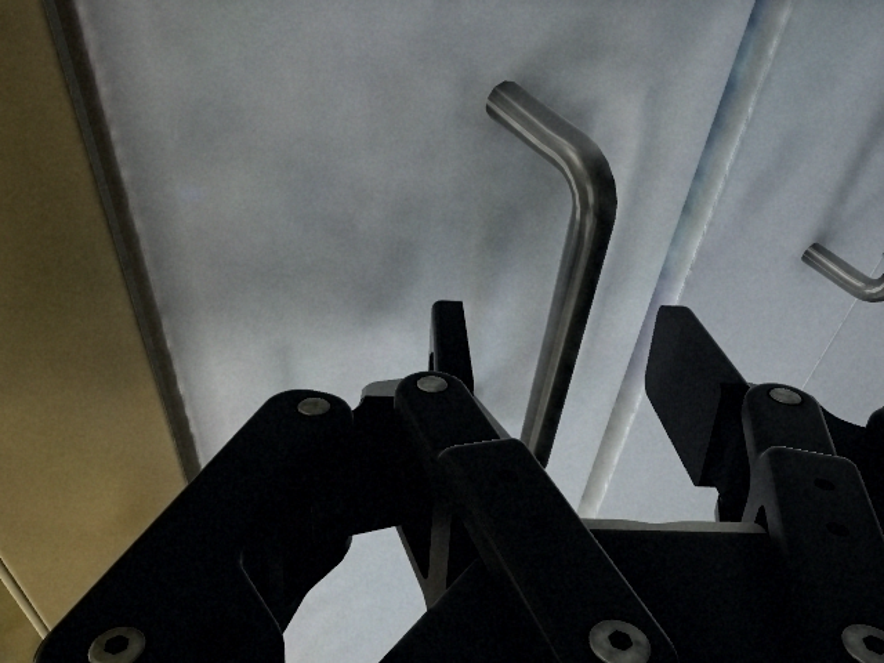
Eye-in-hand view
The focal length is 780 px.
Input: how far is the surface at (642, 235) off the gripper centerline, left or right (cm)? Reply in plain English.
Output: Relative to the jaws, the side-to-side position of the surface at (642, 235) is 3.6 centimeters to the right.
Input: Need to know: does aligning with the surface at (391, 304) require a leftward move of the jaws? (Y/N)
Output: Y
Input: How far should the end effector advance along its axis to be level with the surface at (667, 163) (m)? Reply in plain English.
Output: Along the gripper's pointing direction, the surface at (667, 163) lies ahead of the fingertips by 0.054 meters.
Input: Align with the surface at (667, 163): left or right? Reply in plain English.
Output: For alignment with the surface at (667, 163), the direction of travel is right.
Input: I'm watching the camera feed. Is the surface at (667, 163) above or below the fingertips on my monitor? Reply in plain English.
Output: In the shot, the surface at (667, 163) is above the fingertips.
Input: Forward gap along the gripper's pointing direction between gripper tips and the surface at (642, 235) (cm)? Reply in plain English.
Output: Only counting the approach direction, the surface at (642, 235) is forward of the fingertip plane by 6.1 centimeters.
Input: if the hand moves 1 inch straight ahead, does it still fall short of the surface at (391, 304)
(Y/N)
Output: N
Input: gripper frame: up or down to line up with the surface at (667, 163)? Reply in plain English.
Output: To aim directly at the surface at (667, 163), the end effector must shift, in its own frame, up.
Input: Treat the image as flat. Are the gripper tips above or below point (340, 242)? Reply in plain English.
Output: The gripper tips appear below point (340, 242) in the image.
